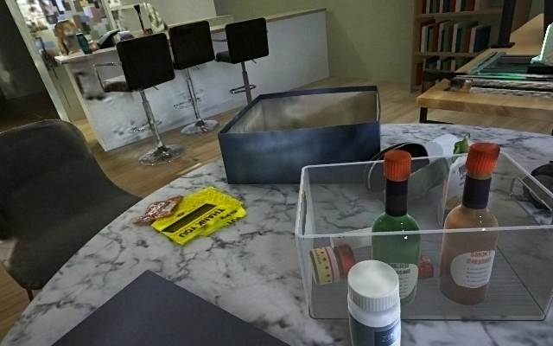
Prompt: camera to the surface at (68,283) distance pls
Response: 495 mm

Prompt: Give the depth of the surface at (290,342) relative to the camera.
Response: 358 mm

Prompt: depth from camera for the yellow flat package @ (209,214)
Response: 602 mm

Prompt: Find the depth of the small reddish-brown packet @ (168,204).
Response: 644 mm

Prompt: So is the dark blue box @ (263,157) further from the camera than 410 mm, would you say?
Response: yep

